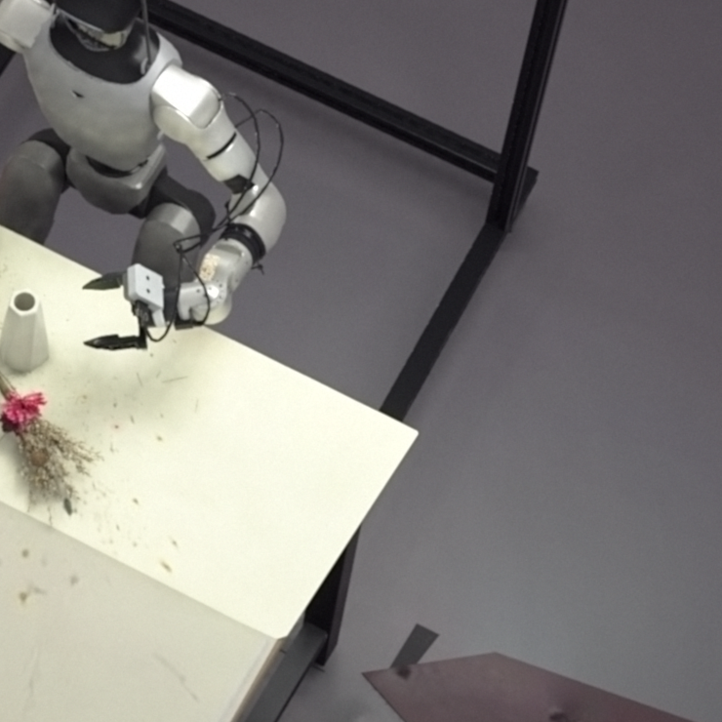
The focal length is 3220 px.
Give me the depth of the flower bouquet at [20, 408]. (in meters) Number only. 4.50
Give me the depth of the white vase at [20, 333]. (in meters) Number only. 4.51
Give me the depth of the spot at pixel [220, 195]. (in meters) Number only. 5.67
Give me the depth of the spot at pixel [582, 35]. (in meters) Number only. 5.90
